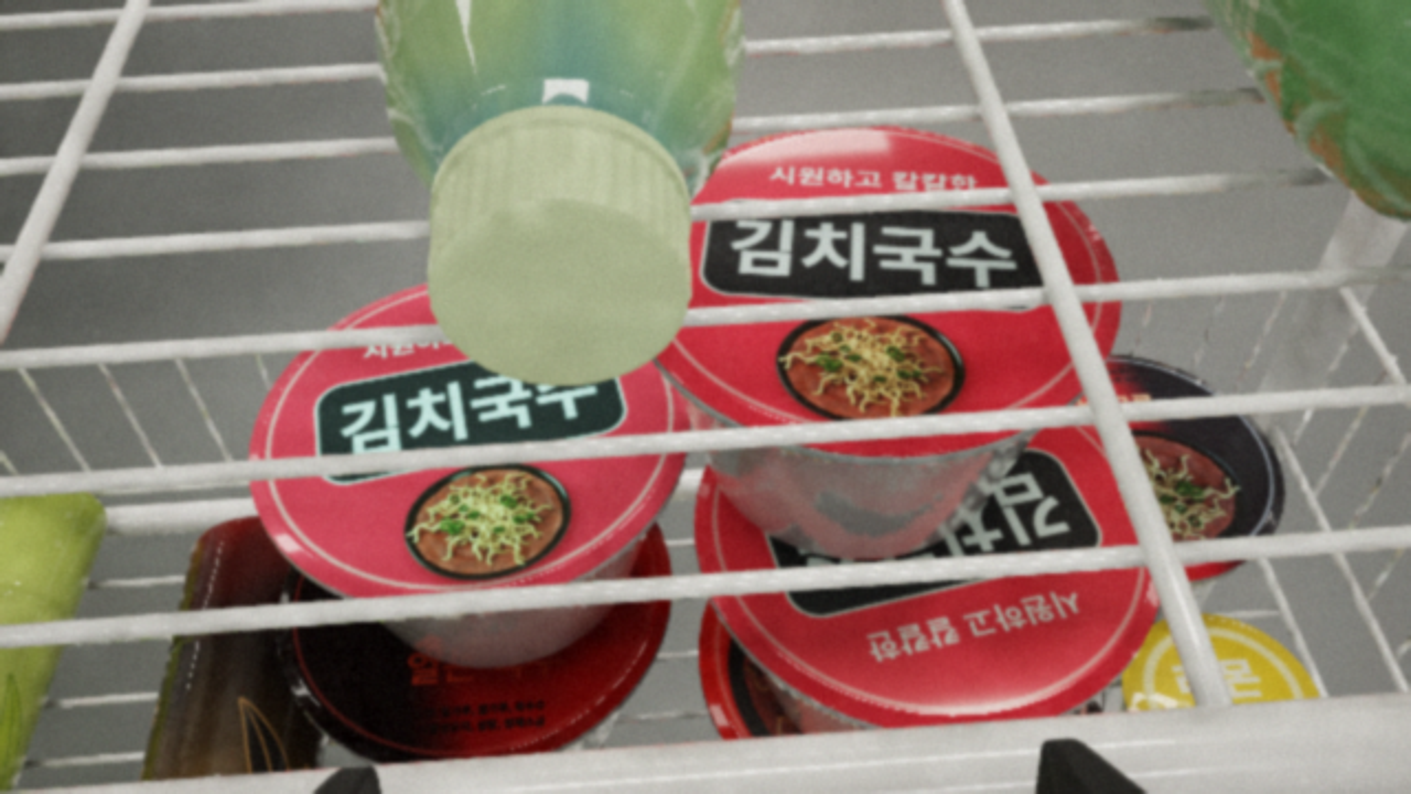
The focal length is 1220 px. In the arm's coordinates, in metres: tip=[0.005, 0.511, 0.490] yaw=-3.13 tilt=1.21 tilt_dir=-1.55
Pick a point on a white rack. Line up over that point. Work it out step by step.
White rack: pixel (1363, 759)
Where the gripper would land: below the image
Offset right in the image ≈ 0.069 m
Offset up in the image ≈ 0.011 m
Image right, in the arm's axes = (cos(yaw), sin(yaw)) = (cos(-3.13), sin(-3.13)) = (-1.000, -0.012)
Image up, in the arm's axes = (-sin(yaw), cos(yaw)) = (0.012, -1.000)
Move = offset right * image right + offset up * image up = 0.069 * (-1.000, -0.012) + 0.011 * (0.012, -1.000) = (-0.069, -0.012) m
Goal = tip + move = (0.005, 0.511) + (-0.069, -0.012) = (-0.064, 0.499) m
Distance to move = sqrt((-0.069)^2 + (-0.012)^2) = 0.070 m
Lined up to begin with (within 0.02 m)? 0.070 >= 0.02, so no
